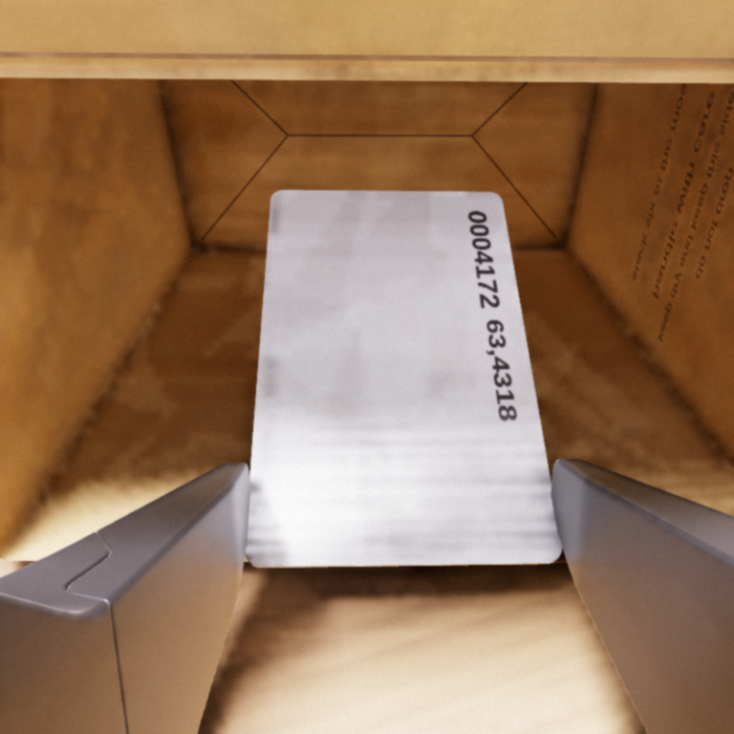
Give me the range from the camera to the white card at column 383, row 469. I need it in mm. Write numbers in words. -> One hundred thirteen millimetres.
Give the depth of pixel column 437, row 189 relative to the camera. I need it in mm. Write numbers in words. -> Two hundred thirty-six millimetres.
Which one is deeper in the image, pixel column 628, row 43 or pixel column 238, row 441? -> Pixel column 238, row 441.
